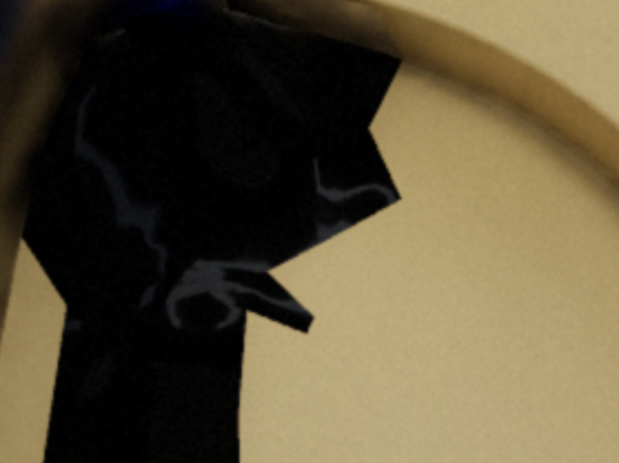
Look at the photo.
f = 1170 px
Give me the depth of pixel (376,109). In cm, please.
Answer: 12.4 cm
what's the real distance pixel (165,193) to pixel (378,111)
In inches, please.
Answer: 1.0 in
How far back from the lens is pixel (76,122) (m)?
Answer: 0.123 m
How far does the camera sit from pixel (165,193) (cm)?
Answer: 11.7 cm
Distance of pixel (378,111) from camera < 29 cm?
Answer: yes
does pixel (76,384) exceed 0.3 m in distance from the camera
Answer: no
